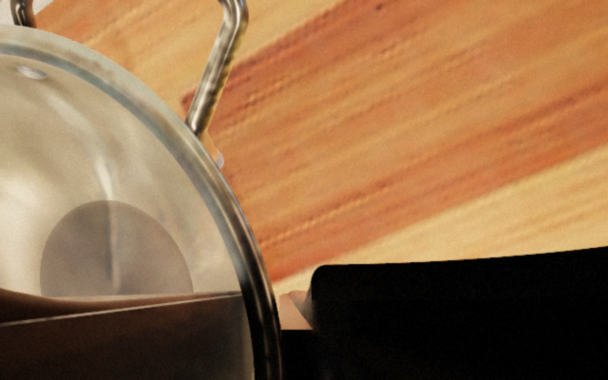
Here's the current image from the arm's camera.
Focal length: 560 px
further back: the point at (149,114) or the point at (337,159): the point at (337,159)
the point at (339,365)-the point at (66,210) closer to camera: the point at (339,365)
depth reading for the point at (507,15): 13 centimetres
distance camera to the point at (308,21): 14 centimetres
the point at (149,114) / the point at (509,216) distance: 9 centimetres
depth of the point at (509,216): 13 centimetres
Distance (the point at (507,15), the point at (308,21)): 5 centimetres
